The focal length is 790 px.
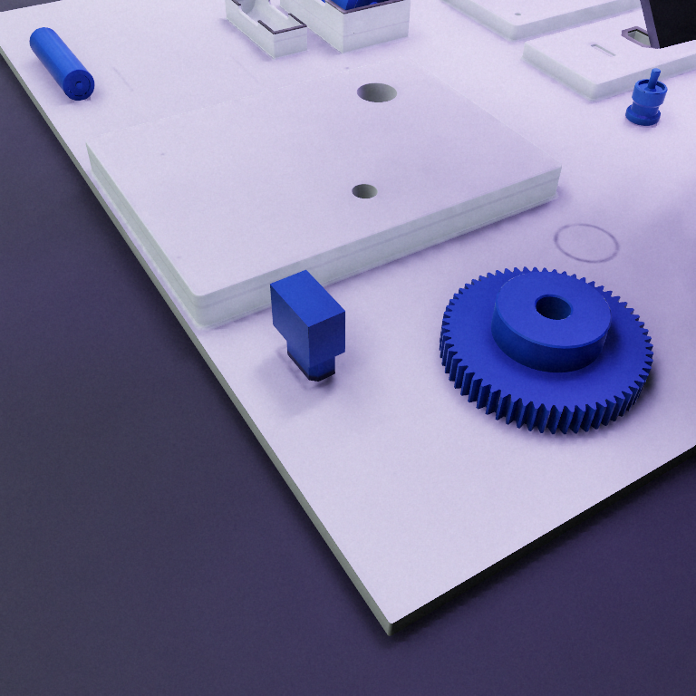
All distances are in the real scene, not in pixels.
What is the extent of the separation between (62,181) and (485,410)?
0.645ft

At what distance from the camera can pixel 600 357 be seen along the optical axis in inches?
9.11

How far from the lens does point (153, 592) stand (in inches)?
7.65

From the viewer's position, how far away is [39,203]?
30.7 centimetres

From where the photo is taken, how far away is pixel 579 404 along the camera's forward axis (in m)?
0.22

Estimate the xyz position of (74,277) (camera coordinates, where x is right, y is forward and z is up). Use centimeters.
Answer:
(-9.5, 27.7, 2.4)

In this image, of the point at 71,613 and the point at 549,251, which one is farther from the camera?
the point at 549,251

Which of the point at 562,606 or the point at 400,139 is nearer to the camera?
the point at 562,606

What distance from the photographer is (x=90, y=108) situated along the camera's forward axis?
1.135ft

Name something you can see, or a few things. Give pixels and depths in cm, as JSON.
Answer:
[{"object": "small blue stepped cylinder", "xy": [647, 113], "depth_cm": 34.3}, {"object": "small blue block", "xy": [310, 325], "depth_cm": 21.4}, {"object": "large blue gear", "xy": [575, 376], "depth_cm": 22.6}]

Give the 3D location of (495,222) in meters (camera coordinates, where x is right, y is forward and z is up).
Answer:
(0.054, 0.294, 0.046)

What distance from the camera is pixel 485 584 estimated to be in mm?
198

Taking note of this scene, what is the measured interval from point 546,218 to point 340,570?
0.528ft

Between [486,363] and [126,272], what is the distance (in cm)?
13.2

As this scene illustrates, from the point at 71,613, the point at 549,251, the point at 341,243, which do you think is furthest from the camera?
the point at 549,251

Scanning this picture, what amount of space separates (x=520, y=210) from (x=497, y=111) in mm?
75

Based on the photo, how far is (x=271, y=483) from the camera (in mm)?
218

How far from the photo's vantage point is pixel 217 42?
39.5cm
